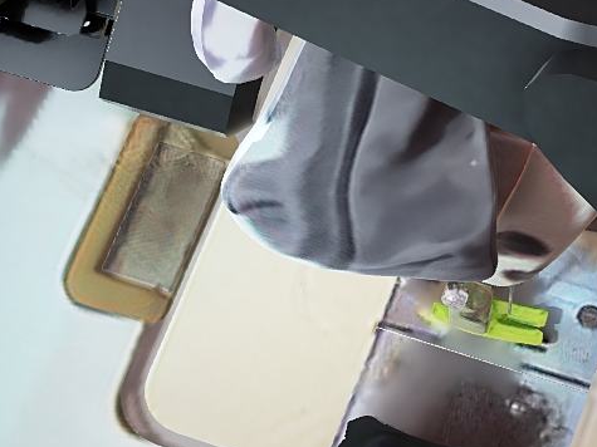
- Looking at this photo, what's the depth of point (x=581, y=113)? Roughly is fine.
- ~32 cm
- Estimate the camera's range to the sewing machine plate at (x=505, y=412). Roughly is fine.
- ~65 cm
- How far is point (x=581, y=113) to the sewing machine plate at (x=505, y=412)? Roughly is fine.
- ~34 cm
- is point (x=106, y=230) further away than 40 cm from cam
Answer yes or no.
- Yes
